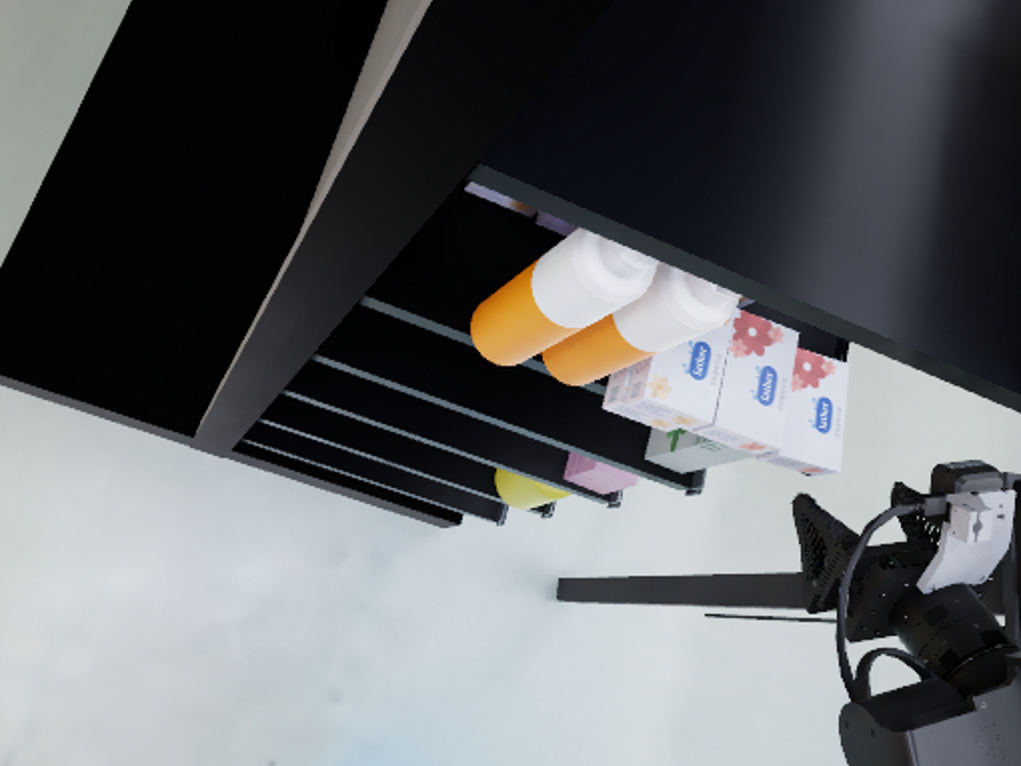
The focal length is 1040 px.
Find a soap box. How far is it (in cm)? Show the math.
Location: (769, 379)
Edge pixels: (734, 445), (776, 324)
Apparent size = sqrt((776 - 734)^2 + (445 - 324)^2) = 128 px
Physical size: about 10.3 cm
Distance from the camera = focal length * physical size / apparent size = 1040 * 10.3 / 128 = 83.7 cm
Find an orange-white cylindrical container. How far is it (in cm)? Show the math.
Location: (537, 323)
Edge pixels: (518, 274), (561, 339)
Apparent size = sqrt((561 - 518)^2 + (339 - 274)^2) = 78 px
Physical size: about 5.4 cm
Distance from the camera = focal length * physical size / apparent size = 1040 * 5.4 / 78 = 72.0 cm
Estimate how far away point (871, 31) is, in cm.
67.2
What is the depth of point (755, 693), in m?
2.05
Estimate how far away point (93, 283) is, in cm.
168.7
